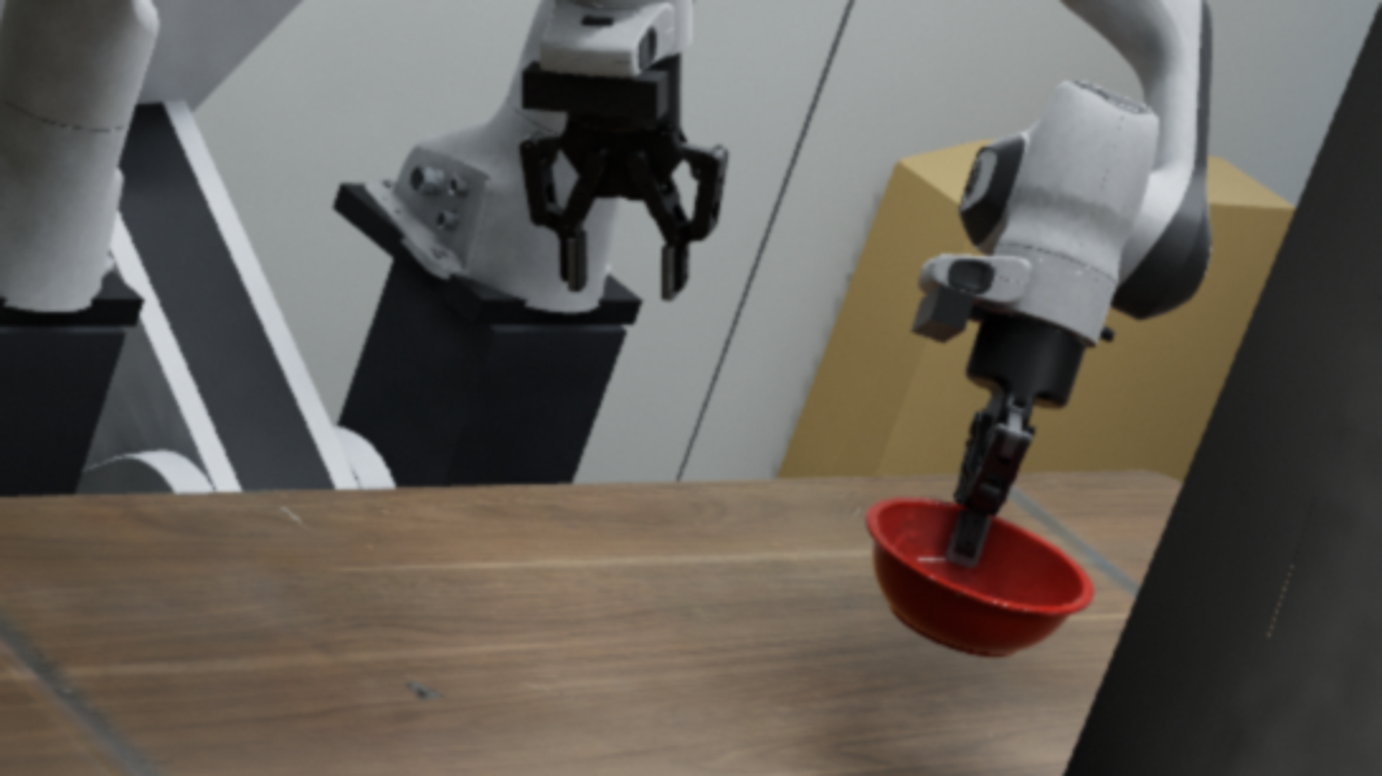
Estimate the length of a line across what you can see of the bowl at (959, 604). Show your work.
Actual span ≈ 14.2 cm
Edge pixels: (872, 542), (1067, 620)
Span in pixels = √((1067 − 872)² + (620 − 542)²) = 210 px
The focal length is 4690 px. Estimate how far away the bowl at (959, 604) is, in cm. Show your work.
Distance from the camera = focal length × actual span ÷ span in pixels = 4690 × 14.2 ÷ 210 = 317.1 cm
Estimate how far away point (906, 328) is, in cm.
477.5
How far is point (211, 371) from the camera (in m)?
3.656
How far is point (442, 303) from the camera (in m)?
3.753
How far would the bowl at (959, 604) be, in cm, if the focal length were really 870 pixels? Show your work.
Distance from the camera = focal length × actual span ÷ span in pixels = 870 × 14.2 ÷ 210 = 58.8 cm
